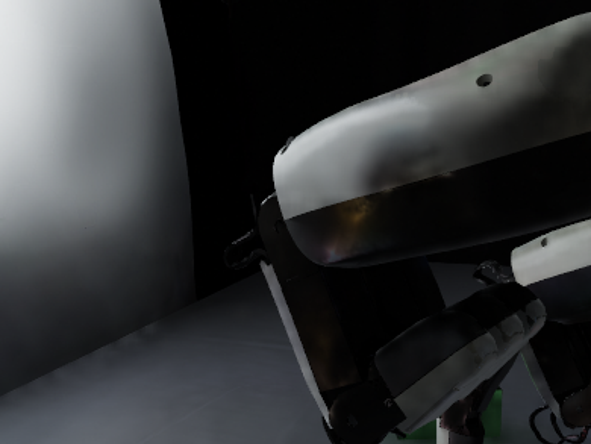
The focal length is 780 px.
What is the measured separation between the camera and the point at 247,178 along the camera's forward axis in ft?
3.685

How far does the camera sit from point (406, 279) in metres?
0.236

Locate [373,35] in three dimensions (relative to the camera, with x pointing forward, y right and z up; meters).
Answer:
(1.077, 0.103, 0.247)

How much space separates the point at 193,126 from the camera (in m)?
1.131

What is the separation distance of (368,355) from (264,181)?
3.037 feet

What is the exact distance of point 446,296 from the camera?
2.548 feet

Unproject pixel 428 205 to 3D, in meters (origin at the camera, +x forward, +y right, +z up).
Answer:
(0.175, 0.029, 0.003)

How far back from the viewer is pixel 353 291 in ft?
0.692

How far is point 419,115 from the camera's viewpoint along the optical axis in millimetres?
175

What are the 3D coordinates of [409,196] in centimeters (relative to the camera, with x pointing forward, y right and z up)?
(17.8, 2.6, 0.6)

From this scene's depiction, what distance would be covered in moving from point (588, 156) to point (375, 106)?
0.048m

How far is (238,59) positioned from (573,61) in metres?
0.962

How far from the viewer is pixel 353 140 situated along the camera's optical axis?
7.29 inches

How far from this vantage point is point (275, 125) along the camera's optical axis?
1.111m

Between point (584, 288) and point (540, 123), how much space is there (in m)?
0.192

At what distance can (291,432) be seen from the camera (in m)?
0.455
